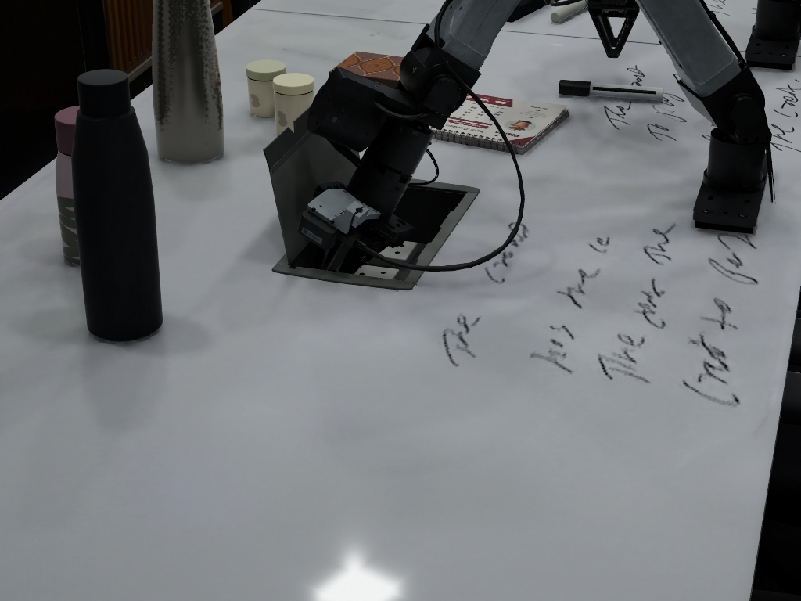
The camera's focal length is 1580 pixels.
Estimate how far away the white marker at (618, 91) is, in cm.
209.2
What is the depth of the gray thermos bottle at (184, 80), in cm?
188.2
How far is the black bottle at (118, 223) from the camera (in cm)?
148.0
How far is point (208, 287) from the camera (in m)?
1.618
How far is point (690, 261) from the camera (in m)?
1.670
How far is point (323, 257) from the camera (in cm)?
170.5
